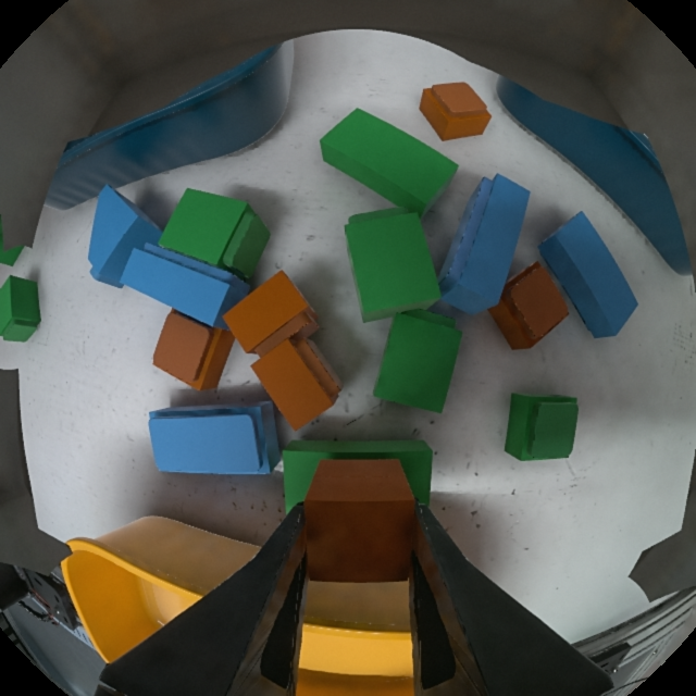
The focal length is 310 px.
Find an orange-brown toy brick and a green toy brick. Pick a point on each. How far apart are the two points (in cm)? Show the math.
Orange-brown toy brick: at (286, 378), depth ~ 11.8 cm
Green toy brick: at (390, 272), depth ~ 11.8 cm
Offset in the image plane ~ 5.8 cm
Depth offset = 11.8 - 11.8 = 0.0 cm
Distance = sqrt(offset in the image plane**2 + depth offset**2) = sqrt(5.8**2 + 0.0**2) = 5.8 cm
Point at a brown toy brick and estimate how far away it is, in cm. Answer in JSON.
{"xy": [360, 514], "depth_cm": 7.9}
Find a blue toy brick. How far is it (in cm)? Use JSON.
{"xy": [211, 285], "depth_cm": 12.0}
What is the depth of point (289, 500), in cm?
12.3
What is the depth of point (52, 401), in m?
0.15
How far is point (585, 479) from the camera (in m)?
0.14
